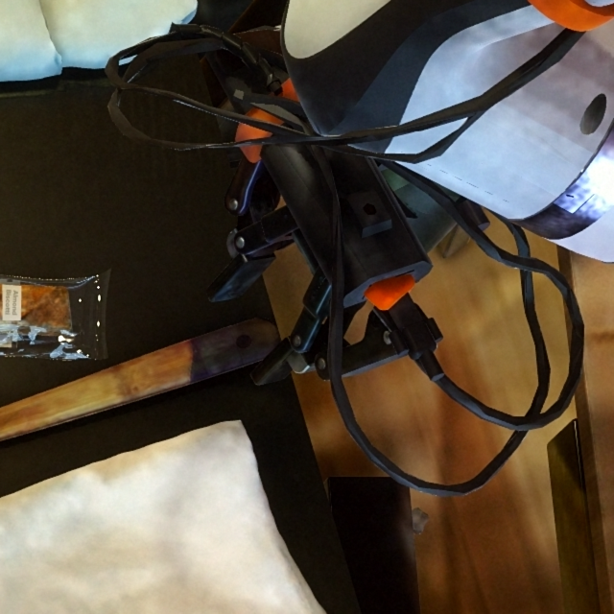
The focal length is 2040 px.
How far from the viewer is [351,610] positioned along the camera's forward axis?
3.467ft

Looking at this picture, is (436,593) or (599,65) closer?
(599,65)

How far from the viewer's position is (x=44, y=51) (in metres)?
1.105

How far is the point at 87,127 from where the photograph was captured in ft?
3.691

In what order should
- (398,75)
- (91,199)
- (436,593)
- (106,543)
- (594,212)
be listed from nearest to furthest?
1. (398,75)
2. (594,212)
3. (106,543)
4. (91,199)
5. (436,593)

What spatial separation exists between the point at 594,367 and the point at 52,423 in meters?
0.312

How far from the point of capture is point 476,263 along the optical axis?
6.585 ft

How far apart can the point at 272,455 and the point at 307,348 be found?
0.107m

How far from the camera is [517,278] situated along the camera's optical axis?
2011 mm

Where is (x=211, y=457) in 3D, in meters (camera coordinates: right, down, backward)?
(-0.049, 0.077, -1.050)

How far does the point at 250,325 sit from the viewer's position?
1092 mm

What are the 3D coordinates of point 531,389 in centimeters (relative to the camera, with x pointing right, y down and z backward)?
(21.7, 8.0, -197.0)

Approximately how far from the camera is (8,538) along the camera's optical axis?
101.2 cm

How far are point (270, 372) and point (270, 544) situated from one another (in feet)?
0.312

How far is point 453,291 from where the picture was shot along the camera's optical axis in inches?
78.36

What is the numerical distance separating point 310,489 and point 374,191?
0.887 ft

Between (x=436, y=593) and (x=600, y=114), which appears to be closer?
(x=600, y=114)
